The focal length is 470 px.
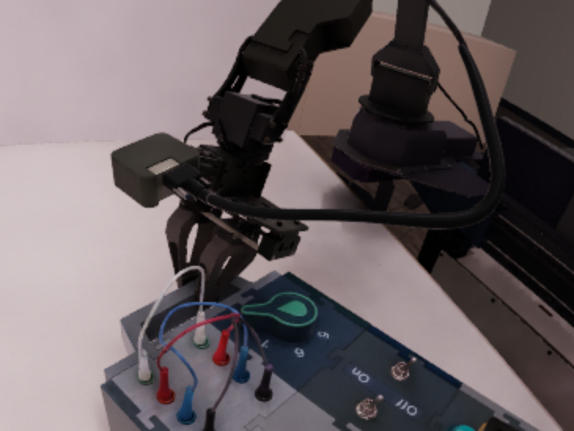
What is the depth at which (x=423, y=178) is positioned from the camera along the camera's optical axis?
0.684 m

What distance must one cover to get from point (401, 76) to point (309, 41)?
1.184ft

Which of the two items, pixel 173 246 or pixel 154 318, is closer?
pixel 154 318

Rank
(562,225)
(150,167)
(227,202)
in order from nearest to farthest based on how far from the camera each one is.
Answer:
(227,202)
(150,167)
(562,225)

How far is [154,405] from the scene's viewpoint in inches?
12.08

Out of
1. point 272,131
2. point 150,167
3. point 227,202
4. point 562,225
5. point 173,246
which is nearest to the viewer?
point 227,202

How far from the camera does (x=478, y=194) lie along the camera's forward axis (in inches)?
26.63

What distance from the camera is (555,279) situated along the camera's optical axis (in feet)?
2.177

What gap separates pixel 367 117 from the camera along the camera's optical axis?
2.279 feet

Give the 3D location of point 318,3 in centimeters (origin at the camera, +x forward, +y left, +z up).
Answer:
(35.9, -2.5, 17.4)

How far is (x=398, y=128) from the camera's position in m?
0.671

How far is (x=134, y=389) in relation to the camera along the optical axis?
0.315m

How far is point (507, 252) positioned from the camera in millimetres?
707

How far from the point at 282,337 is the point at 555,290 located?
49.1 centimetres

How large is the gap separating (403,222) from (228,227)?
16.5 cm

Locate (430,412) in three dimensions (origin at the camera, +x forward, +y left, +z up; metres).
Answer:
(0.338, -0.114, -0.156)

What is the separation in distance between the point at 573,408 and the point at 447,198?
426 millimetres

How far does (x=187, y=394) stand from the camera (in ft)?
0.941

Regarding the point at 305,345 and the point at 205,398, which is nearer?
the point at 205,398

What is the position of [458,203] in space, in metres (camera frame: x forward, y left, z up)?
(0.781, -0.298, 0.023)

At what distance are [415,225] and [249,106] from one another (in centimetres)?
15.5

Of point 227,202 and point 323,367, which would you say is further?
point 323,367

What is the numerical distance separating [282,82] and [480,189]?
1.493ft
